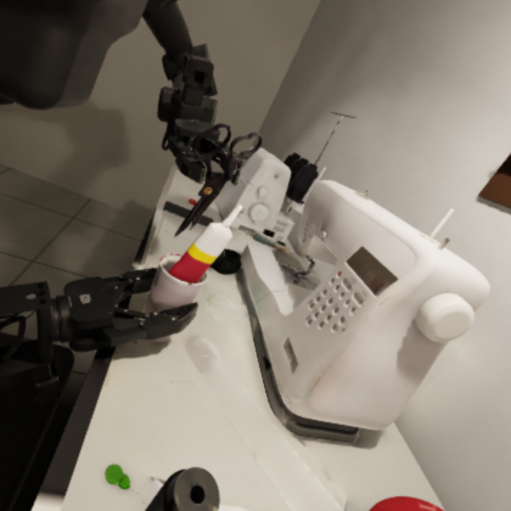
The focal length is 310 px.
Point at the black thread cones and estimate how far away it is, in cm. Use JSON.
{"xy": [307, 173], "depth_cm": 97.4}
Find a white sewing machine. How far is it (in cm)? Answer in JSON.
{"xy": [422, 295], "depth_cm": 36.9}
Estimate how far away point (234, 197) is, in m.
1.048
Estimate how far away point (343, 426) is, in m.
0.468
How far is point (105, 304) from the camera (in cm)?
37.8
